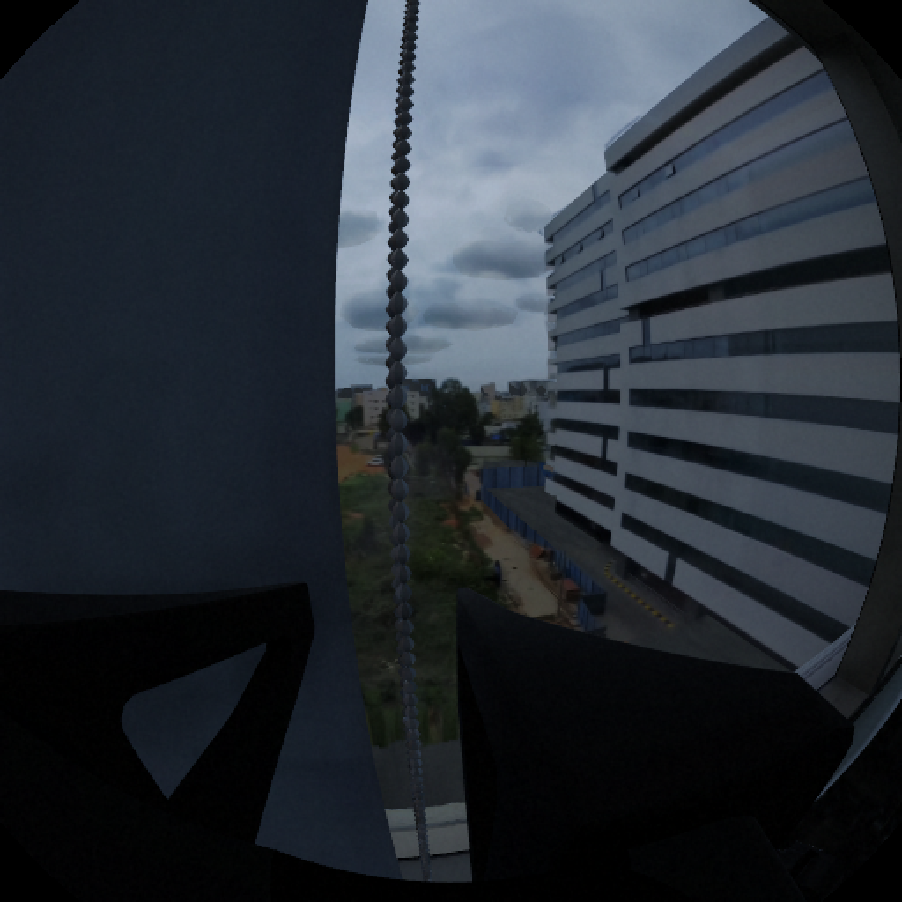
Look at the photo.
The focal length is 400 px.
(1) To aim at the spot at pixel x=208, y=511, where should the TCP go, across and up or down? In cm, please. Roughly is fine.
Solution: left 6 centimetres, up 1 centimetre
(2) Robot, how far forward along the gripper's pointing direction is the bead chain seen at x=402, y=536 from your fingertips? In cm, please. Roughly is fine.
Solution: about 2 centimetres
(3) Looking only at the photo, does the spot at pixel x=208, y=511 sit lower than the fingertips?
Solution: no
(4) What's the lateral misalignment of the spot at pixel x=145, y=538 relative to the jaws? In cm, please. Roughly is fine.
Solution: left 9 centimetres
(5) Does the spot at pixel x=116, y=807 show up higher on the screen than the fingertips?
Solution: no
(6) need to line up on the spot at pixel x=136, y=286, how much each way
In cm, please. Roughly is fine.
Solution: left 9 centimetres, up 9 centimetres
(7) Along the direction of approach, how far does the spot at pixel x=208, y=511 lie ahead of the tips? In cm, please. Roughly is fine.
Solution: about 3 centimetres
